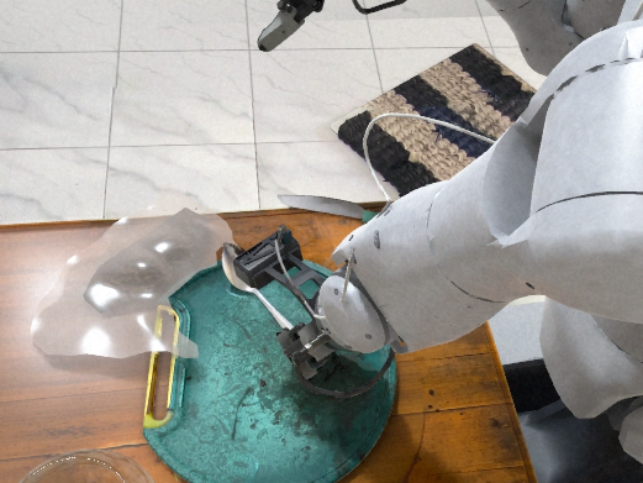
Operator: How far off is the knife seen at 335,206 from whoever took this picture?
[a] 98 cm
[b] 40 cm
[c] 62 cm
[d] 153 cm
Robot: [a]
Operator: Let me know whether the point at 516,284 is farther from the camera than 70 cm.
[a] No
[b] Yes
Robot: [a]
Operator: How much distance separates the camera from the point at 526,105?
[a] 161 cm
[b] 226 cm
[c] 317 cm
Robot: [b]
